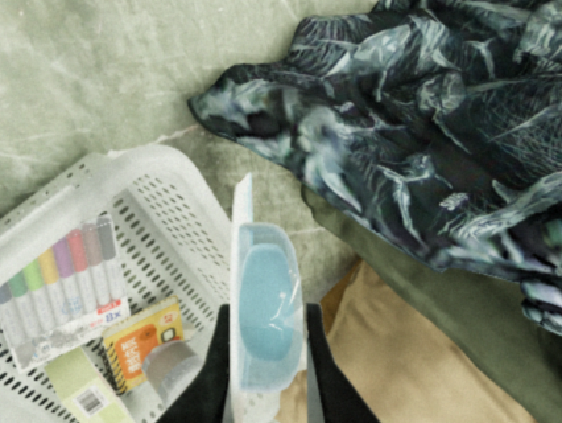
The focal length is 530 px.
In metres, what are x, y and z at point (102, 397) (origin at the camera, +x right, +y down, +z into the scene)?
(-0.155, 0.159, 0.467)

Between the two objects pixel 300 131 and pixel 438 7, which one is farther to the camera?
pixel 438 7

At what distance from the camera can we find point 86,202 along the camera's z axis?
0.977 feet

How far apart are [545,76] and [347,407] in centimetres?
34.1

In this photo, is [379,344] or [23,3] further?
[379,344]

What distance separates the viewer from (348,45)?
0.42 m

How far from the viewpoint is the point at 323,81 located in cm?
40.5

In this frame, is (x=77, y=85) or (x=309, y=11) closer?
(x=77, y=85)

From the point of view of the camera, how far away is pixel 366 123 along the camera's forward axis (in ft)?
1.23

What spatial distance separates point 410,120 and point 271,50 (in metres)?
0.15

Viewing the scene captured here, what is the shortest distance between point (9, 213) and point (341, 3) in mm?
330

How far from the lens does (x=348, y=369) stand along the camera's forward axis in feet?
1.66

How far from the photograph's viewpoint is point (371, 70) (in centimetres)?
42.4

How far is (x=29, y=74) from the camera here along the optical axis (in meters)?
0.34

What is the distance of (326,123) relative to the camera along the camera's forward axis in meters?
0.35

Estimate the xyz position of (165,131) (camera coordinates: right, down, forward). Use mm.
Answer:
(-95, -66, 431)

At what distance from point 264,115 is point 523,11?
247mm
